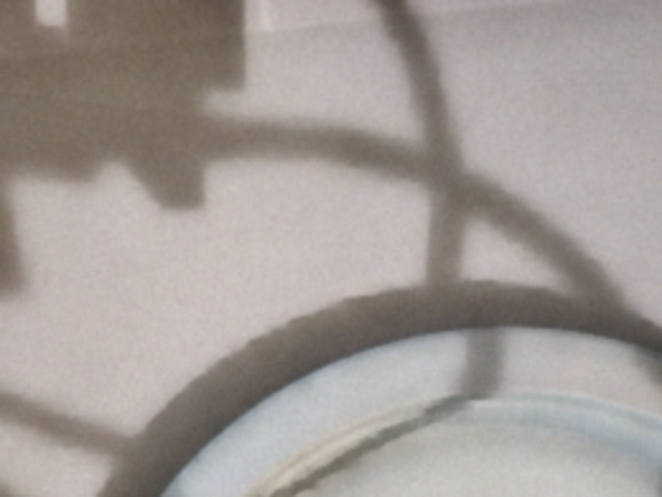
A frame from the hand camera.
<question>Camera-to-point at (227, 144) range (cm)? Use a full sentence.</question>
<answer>Relative to the camera, the point at (227, 144) sits at a depth of 28.2 cm.</answer>
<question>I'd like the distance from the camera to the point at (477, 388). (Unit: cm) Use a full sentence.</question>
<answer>Measured from the camera, the point at (477, 388) is 27.1 cm away.</answer>
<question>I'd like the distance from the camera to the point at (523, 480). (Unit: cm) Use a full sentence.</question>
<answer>From the lens, the point at (523, 480) is about 28.7 cm away.</answer>
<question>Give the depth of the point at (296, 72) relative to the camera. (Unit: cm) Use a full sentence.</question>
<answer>The range from the camera to the point at (296, 72) is 28.2 cm.</answer>
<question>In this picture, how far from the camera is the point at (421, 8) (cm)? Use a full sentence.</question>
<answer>Looking through the camera, the point at (421, 8) is about 28.3 cm away.</answer>
